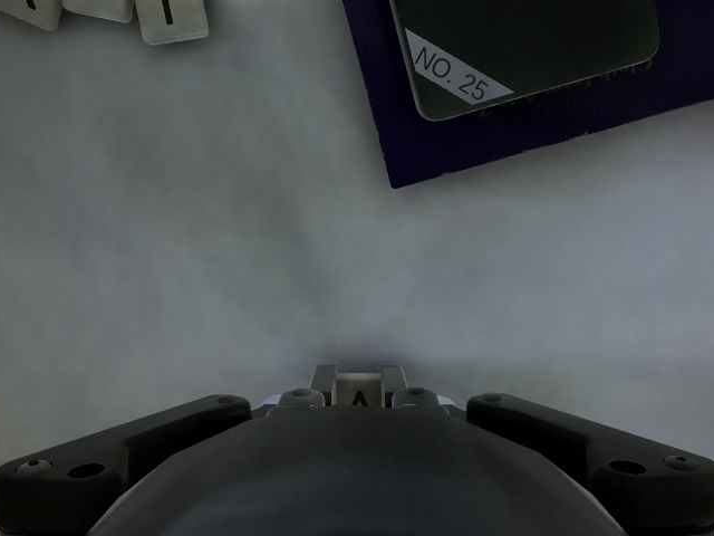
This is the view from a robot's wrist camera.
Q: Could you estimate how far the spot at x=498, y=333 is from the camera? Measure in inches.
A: 7.9
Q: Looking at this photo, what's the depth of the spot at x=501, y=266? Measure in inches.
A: 7.6
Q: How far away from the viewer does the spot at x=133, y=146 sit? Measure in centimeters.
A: 18.6
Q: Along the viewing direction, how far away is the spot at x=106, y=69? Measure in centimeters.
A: 18.0
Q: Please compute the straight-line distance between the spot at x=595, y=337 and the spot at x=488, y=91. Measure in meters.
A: 0.110
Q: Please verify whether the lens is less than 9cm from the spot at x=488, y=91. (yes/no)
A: No.
